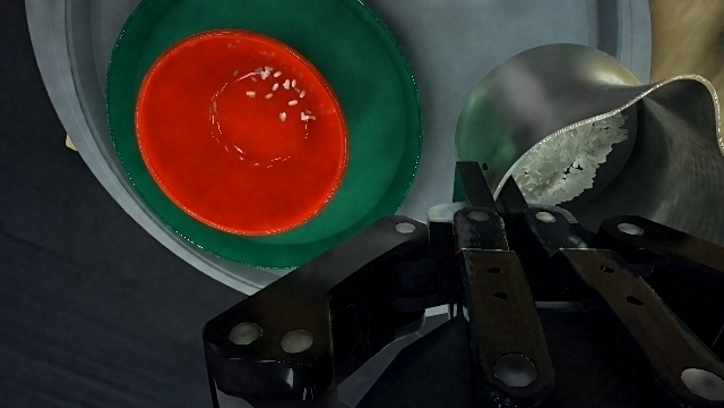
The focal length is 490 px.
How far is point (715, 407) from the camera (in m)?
0.06
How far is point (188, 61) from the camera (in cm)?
25.2
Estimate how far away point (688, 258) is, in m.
0.10
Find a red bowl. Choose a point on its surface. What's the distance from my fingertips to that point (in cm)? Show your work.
Where the fingertips would meet: pixel (475, 188), depth ≈ 16.7 cm
Red bowl: pixel (210, 143), depth ≈ 29.7 cm
Ahead = object depth − fingertip depth = 29.7 − 16.7 = 13.0 cm
Right of the fingertips ≈ -13.0 cm
Down from the fingertips ≈ -3.1 cm
Straight-line distance = √(ahead² + right² + down²) = √(13.0² + (-13.0)² + (-3.1)²) = 18.6 cm
